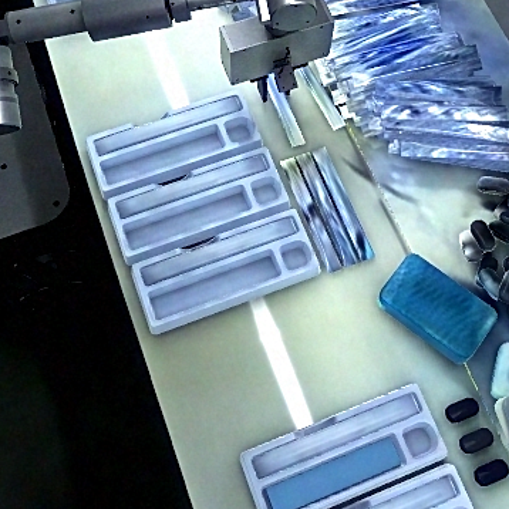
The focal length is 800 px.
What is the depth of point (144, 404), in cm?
172.9
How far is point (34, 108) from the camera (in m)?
1.686
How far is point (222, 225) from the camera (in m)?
1.103
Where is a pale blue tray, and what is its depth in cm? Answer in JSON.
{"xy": [245, 283], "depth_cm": 109.1}
